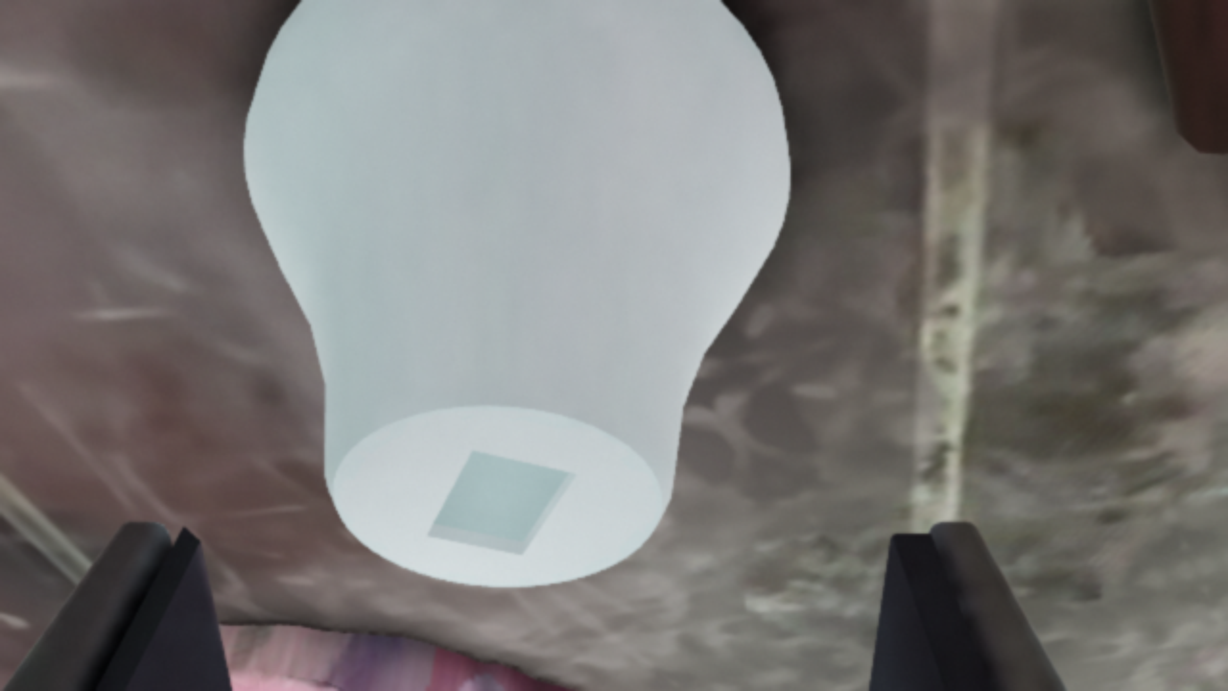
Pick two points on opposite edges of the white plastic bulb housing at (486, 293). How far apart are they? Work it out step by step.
True size ≈ 4.4 cm
Edge pixels: (294, 293), (746, 293)
Size in the image = 746 − 294 = 452 px
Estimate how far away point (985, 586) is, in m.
0.083
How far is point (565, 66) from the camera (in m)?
0.100
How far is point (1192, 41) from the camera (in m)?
0.109
